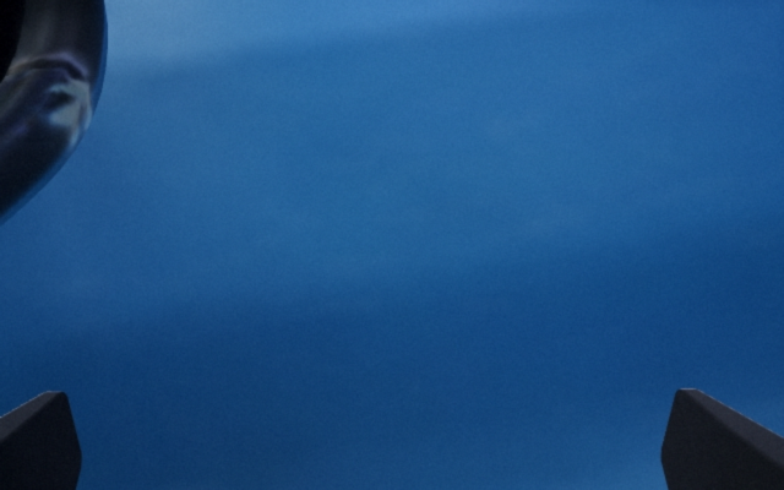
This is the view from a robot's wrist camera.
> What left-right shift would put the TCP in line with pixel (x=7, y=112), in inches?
left by 4.7
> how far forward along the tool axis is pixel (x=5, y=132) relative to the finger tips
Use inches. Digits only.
5.8
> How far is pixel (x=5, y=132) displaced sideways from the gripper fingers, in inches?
left by 4.6
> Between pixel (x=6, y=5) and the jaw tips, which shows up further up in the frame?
pixel (x=6, y=5)
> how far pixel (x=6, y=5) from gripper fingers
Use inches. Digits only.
11.6
